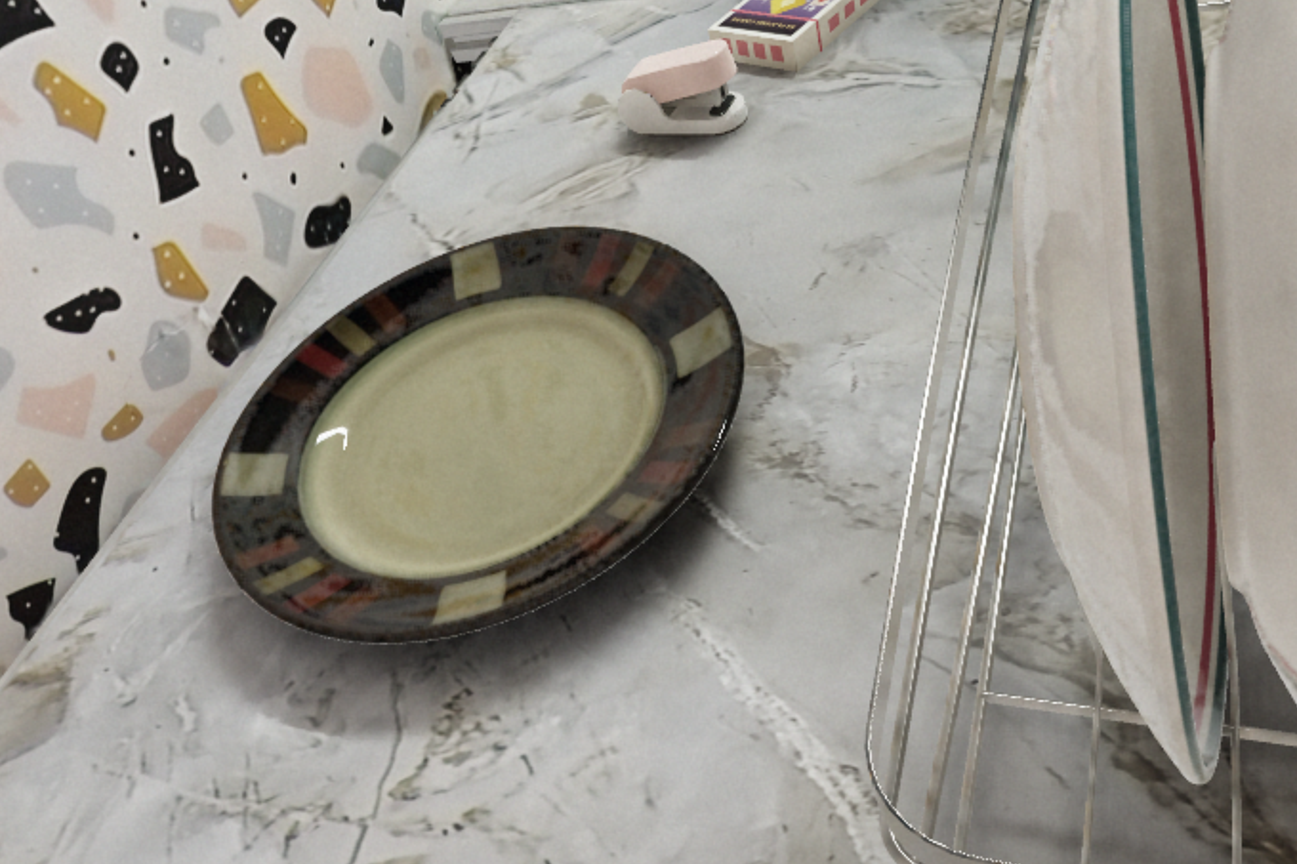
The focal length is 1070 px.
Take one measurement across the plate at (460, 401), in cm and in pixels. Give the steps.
Physical size ≈ 22.2 cm
Edges: (230, 574), (728, 297)
Apparent size = √((728 − 230)² + (574 − 297)²) = 570 px
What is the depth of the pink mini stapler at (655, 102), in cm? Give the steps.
Physical size ≈ 6.0 cm
Edges: (618, 112), (726, 85)
Apparent size = √((726 − 618)² + (112 − 85)²) = 111 px
Depth = focal length × physical size ÷ apparent size = 1070 × 6.0 ÷ 111 = 57.8 cm
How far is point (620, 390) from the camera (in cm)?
43.9
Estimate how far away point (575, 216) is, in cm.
55.0
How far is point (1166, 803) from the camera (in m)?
0.278
